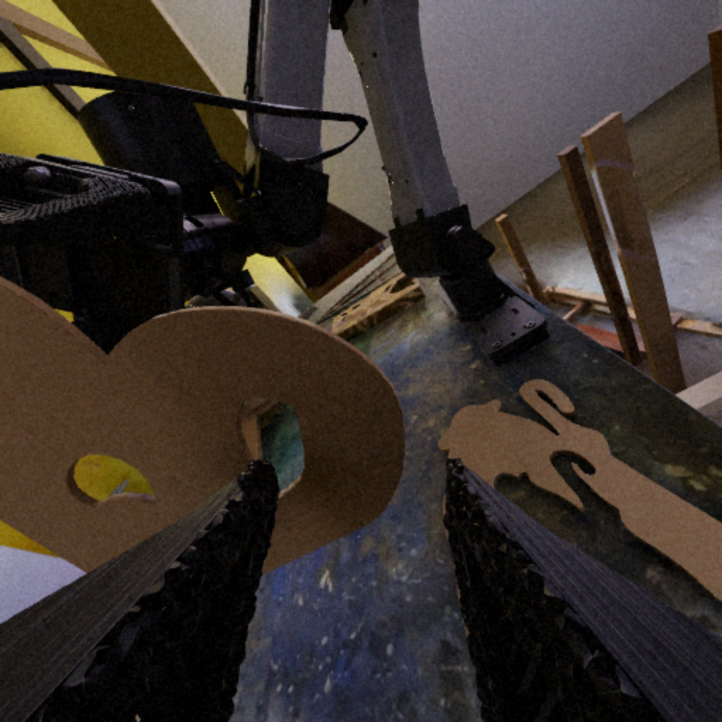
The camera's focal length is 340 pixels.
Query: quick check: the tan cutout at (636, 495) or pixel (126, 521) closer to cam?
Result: Pixel (126, 521)
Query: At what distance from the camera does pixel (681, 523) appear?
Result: 200mm
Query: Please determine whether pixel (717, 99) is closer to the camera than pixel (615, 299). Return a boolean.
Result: True
